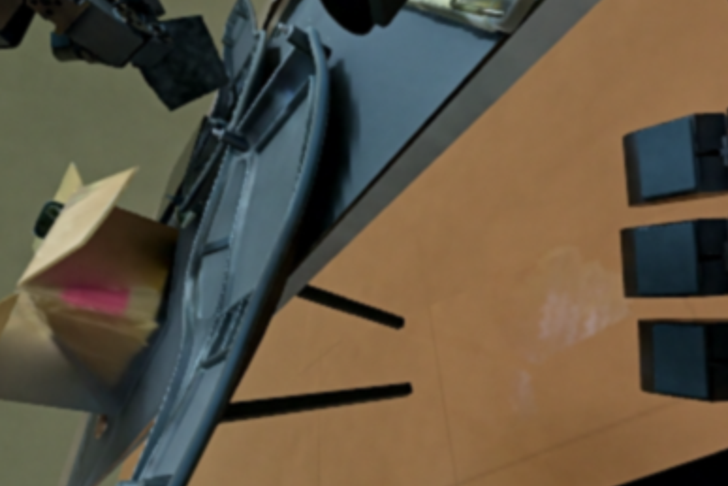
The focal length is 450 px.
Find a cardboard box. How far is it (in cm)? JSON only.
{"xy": [94, 307], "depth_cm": 40.4}
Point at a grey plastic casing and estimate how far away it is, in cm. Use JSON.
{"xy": [204, 375], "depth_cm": 25.6}
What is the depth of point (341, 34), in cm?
29.7
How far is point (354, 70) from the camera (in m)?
0.254
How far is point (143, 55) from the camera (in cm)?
38.4
